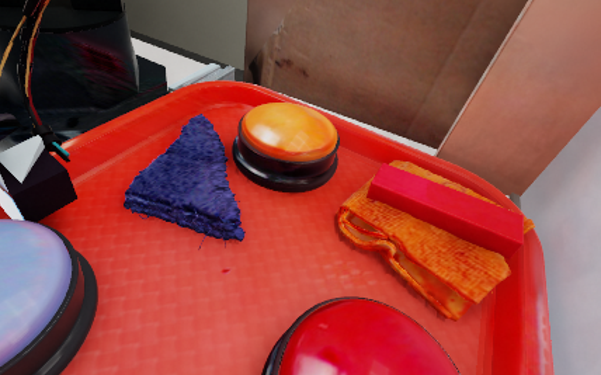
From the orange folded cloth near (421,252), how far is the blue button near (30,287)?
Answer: ~0.180 meters
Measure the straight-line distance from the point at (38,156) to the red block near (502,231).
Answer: ~0.238 meters
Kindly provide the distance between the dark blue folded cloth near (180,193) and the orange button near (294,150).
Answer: ~0.076 meters
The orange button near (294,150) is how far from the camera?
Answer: ~0.213 meters
